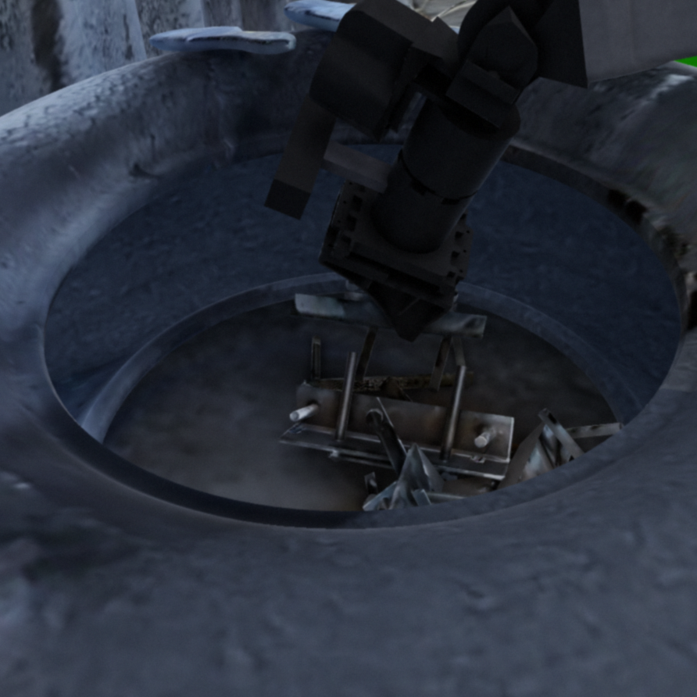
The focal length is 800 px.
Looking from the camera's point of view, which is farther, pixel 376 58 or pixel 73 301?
pixel 73 301

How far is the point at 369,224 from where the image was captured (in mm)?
555

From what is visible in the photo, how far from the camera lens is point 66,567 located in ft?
0.880

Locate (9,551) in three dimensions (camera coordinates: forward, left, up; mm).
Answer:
(274, 121, -72)

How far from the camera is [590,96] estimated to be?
1.921 ft

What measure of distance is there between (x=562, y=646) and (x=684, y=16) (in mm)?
309

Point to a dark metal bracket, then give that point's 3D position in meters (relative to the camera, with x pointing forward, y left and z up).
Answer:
(391, 448), at (0.547, -0.029, -0.068)

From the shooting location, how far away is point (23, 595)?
26.1 cm

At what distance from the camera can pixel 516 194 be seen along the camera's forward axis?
0.789m

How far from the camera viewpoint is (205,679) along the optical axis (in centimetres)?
23.9

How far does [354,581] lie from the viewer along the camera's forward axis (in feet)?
0.867

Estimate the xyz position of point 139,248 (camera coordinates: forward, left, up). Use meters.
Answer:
(0.776, 0.204, 0.097)

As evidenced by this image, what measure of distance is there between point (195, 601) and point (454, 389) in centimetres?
33.9

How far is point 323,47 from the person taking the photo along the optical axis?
65.3 centimetres

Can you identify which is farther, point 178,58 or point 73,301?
point 73,301

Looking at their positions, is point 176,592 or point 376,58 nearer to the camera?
point 176,592

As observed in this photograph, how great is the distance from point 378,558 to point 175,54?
0.504m

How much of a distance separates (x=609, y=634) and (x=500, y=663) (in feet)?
0.117
